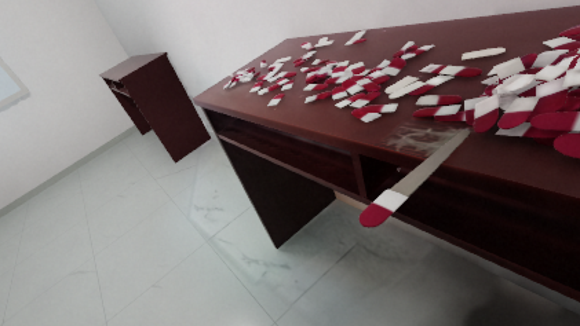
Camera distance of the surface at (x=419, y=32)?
67.3 cm
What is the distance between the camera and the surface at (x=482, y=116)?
36.6 cm
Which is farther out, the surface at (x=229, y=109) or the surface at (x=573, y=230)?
the surface at (x=229, y=109)
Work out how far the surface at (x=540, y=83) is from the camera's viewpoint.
36.6 cm
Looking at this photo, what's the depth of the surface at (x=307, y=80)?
63.5 cm
